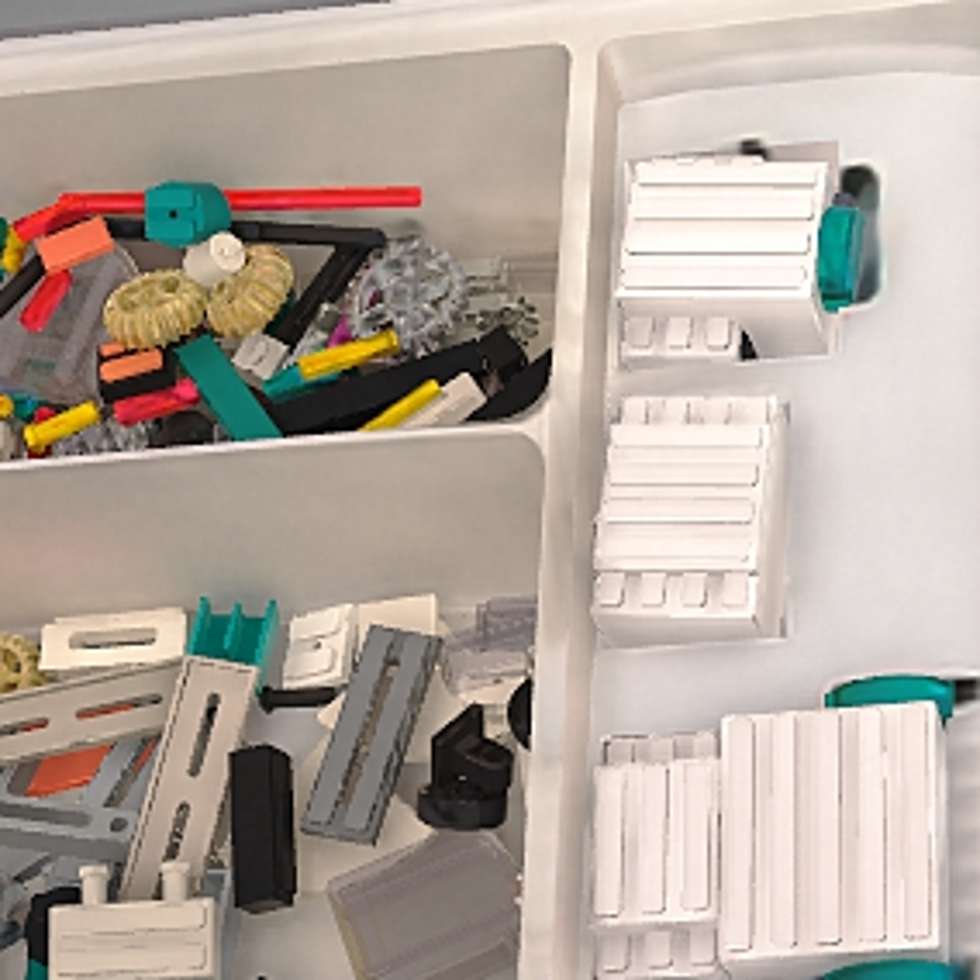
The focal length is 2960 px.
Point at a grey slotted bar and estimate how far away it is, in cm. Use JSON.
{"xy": [329, 822], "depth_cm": 60.2}
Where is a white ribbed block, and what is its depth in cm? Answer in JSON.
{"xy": [678, 902], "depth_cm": 53.1}
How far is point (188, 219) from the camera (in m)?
0.63
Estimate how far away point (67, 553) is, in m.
0.61
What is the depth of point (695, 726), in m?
0.55
